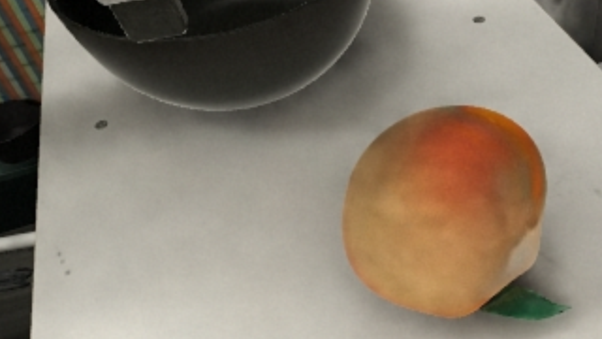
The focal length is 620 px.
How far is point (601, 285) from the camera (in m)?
0.244
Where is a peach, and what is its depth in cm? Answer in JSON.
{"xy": [437, 200], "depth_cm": 19.1}
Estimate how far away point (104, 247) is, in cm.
28.1
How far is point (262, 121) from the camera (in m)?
0.326
